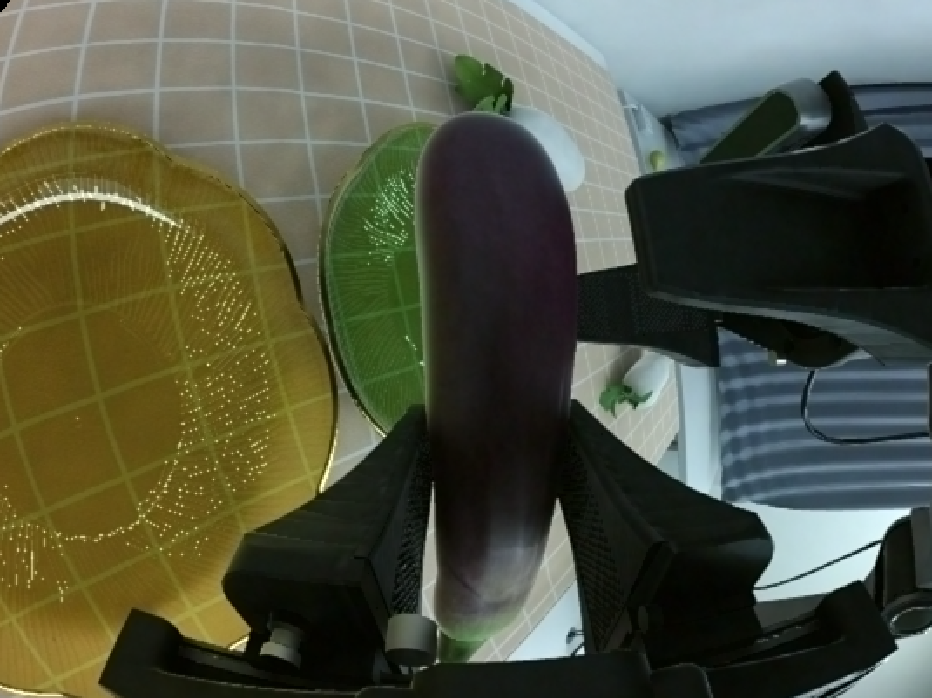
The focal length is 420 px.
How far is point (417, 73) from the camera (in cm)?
27.8
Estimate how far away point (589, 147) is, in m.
0.51
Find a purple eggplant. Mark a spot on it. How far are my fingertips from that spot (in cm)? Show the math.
Where the fingertips would meet: pixel (493, 427), depth ≈ 12.1 cm
Purple eggplant: pixel (476, 244), depth ≈ 8.7 cm
Ahead = object depth − fingertip depth = 8.7 − 12.1 = -3.4 cm
Right of the fingertips ≈ -0.5 cm
Down from the fingertips ≈ -4.3 cm
Distance = √(ahead² + right² + down²) = √((-3.4)² + (-0.5)² + (-4.3)²) = 5.5 cm
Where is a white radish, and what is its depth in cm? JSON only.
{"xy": [634, 383], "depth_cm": 50.8}
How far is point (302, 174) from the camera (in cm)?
21.4
